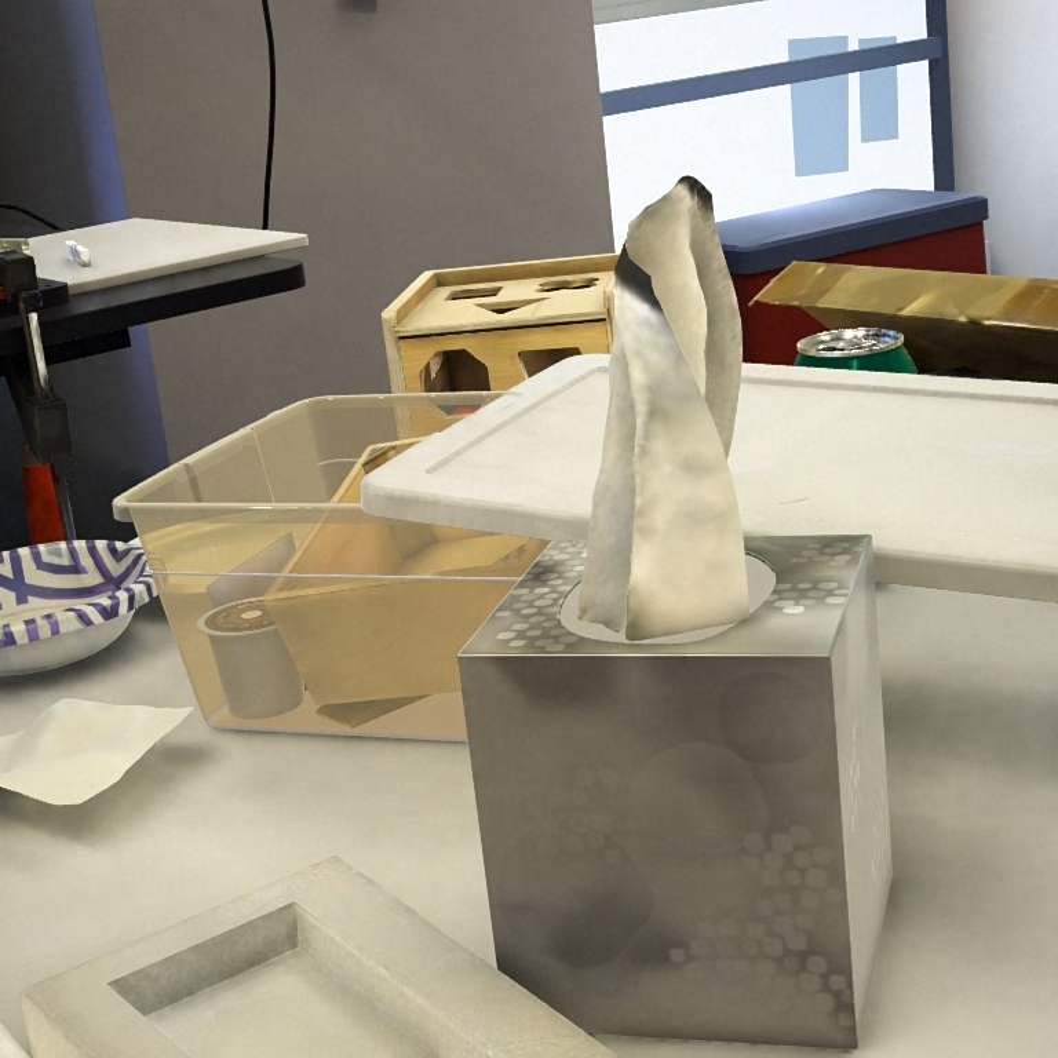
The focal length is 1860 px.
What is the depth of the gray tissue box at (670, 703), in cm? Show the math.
Physical size ≈ 25.6 cm
Endpoints: (641, 212), (691, 1039)
Apparent size = sqrt((691 - 641)^2 + (1039 - 212)^2) = 829 px
Distance = focal length * physical size / apparent size = 1860 * 25.6 / 829 = 57.4 cm
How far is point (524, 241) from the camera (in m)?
2.51
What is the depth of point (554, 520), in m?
0.72
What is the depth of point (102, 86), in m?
2.16
